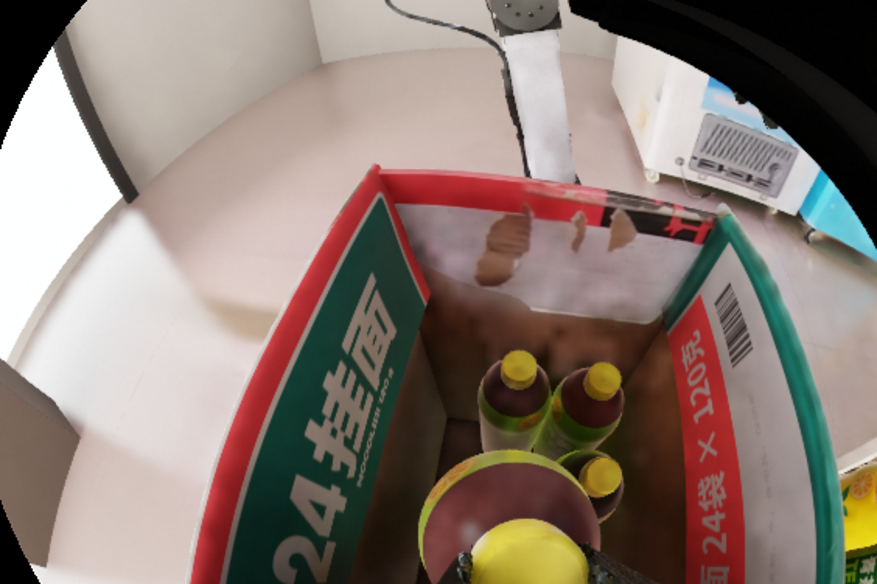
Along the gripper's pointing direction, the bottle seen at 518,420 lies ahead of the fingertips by 23.0 cm.
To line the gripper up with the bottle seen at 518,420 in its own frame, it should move 2.6 cm to the right and 4.0 cm down.
